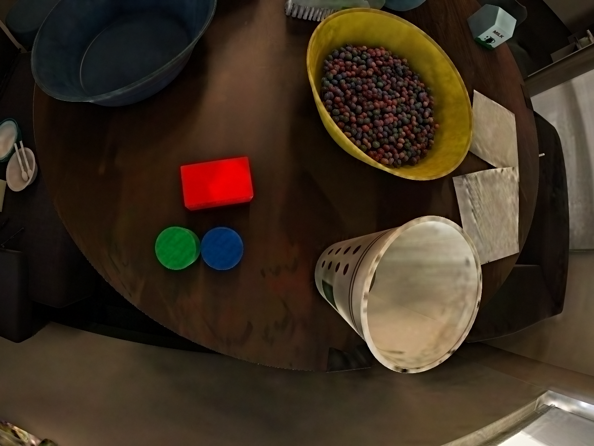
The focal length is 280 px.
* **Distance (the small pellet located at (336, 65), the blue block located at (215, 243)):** 0.190 meters.
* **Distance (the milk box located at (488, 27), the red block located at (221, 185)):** 0.479 meters.
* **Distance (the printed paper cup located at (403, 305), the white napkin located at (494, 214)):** 0.222 meters.
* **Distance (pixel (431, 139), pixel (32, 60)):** 0.385 meters.
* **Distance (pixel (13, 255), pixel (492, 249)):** 1.310 meters.
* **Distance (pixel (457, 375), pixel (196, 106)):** 1.362 meters.
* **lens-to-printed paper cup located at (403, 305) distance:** 0.205 meters.
